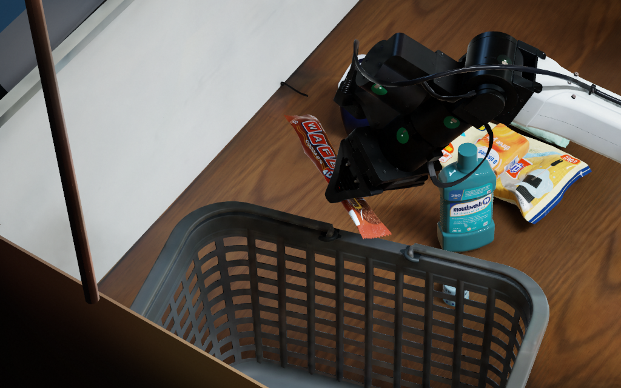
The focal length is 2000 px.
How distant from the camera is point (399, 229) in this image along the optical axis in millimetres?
2644

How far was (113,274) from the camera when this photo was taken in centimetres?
260.7

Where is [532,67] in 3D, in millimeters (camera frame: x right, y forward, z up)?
(217, 1951, 124)

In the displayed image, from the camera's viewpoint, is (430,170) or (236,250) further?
(236,250)

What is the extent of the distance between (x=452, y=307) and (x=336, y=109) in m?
0.400

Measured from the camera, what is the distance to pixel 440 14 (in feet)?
9.652

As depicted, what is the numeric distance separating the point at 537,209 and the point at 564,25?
40.7 cm

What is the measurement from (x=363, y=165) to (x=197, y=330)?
0.358 meters

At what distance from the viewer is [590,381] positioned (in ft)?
8.048

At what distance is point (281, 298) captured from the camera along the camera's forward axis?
2.358 m

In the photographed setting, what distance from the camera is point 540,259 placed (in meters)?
2.597

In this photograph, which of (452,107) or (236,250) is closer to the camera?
(452,107)

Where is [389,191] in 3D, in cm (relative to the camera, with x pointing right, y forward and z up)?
(10.7, 269.3, 0.4)

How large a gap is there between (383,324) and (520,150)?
42.8cm

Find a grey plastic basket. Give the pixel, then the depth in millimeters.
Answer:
[203, 231], 2294 millimeters

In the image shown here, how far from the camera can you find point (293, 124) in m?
2.207

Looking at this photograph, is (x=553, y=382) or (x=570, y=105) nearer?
(x=570, y=105)

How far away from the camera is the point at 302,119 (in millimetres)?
2219

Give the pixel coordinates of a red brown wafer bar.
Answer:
[324, 153]
